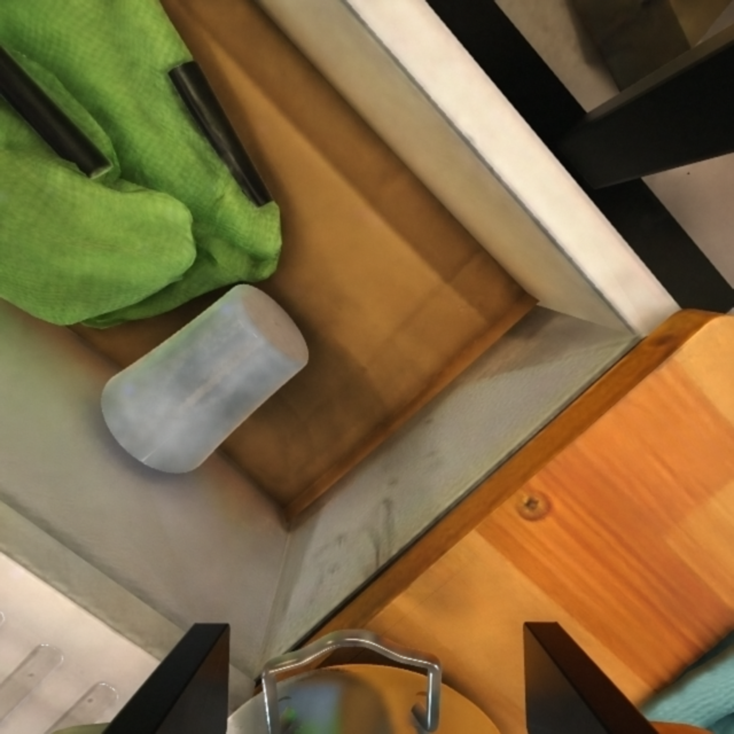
> How long is it, the light blue cup at (187, 420)?
about 76 millimetres
> Before I do anything, I need to know how wide the light blue cup at (187, 420) is.
about 41 millimetres
> I want to know how far the light blue cup at (187, 420) is from the camera.
about 158 millimetres
